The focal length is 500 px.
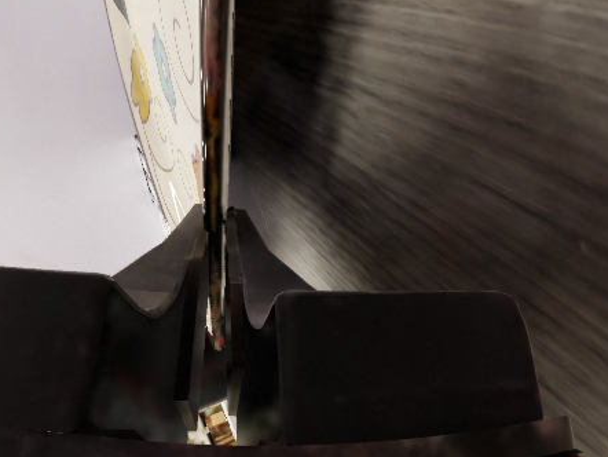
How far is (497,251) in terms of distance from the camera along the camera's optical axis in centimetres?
7.5

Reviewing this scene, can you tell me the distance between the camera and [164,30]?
0.502 ft

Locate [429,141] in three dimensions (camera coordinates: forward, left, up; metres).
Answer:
(0.081, -0.021, 0.014)

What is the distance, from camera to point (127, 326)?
0.042 metres

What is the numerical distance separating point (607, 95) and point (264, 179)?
0.425ft

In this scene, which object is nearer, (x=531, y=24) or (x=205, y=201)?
(x=531, y=24)

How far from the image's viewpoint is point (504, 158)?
0.067m

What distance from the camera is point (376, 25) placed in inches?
3.18

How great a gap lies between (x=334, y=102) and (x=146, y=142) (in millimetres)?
185

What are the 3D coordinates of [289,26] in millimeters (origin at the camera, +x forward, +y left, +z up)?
(109, 3, 47)

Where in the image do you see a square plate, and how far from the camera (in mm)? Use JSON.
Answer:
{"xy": [176, 52], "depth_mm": 143}

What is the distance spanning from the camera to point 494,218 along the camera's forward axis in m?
0.073

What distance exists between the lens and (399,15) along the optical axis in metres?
0.074

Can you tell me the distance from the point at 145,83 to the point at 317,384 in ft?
0.823

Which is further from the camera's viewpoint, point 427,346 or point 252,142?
point 252,142

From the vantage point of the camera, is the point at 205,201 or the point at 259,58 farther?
the point at 259,58

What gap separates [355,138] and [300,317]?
7.2cm

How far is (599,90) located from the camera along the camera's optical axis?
0.048 metres
